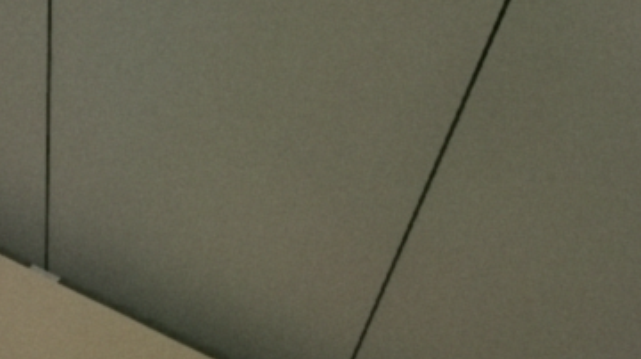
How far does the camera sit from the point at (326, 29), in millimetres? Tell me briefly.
About 937 mm.
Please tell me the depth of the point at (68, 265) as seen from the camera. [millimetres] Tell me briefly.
1366 mm.
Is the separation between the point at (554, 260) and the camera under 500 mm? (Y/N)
N
